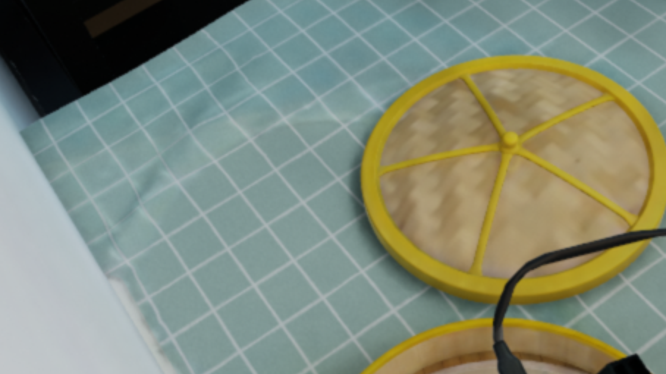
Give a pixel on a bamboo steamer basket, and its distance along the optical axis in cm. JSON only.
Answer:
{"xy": [434, 345], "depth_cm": 54.9}

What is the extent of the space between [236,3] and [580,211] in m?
1.439

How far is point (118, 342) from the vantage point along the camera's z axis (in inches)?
18.68

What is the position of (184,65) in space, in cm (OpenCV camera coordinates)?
(-15.7, -12.8, 84.4)

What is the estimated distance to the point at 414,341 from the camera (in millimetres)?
534

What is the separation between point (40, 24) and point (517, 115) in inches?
43.55

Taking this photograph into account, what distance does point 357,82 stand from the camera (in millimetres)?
785

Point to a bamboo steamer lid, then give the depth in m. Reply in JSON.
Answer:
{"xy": [599, 170], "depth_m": 0.643}

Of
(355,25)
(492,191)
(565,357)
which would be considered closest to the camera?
(565,357)

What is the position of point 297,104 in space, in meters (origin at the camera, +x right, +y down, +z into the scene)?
(-0.035, -0.080, 0.782)

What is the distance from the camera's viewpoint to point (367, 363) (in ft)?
1.992

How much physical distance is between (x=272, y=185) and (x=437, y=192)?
16.0 cm

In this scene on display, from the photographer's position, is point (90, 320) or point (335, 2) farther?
point (335, 2)

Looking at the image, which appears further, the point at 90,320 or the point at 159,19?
the point at 159,19

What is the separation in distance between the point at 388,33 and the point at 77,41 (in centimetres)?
93.9

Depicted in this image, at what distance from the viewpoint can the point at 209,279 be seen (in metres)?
0.679

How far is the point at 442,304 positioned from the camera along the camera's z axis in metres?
0.626

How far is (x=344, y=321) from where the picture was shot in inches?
24.90

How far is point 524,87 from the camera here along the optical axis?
2.336ft
